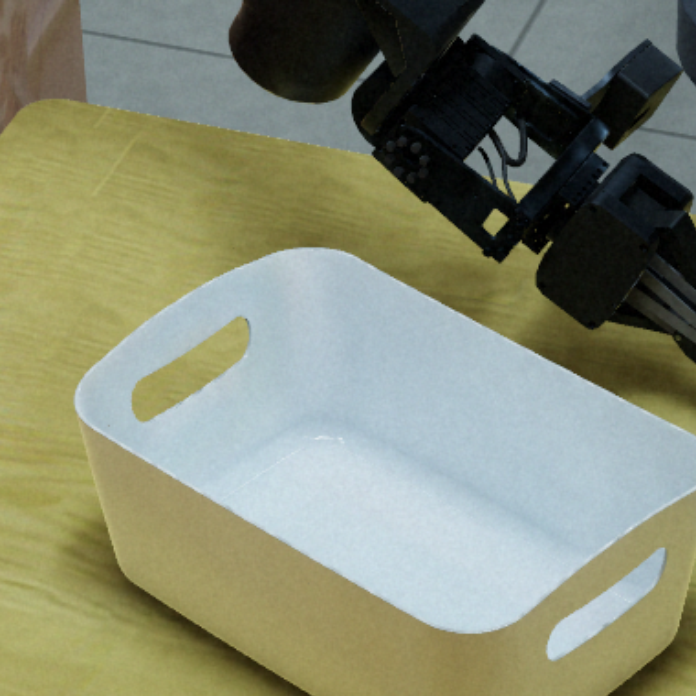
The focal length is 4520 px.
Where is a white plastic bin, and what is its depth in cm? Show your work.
Pixel: (557, 522)
Opposite edges: (102, 357), (660, 651)
Size in pixels = sqrt((660 - 102)^2 + (651 - 357)^2) = 631 px
True size: about 33.2 cm
Depth = focal length * true size / size in pixels = 4520 * 33.2 / 631 = 237.8 cm
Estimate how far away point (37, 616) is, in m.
2.397
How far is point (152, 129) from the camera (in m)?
2.753
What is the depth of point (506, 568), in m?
2.403
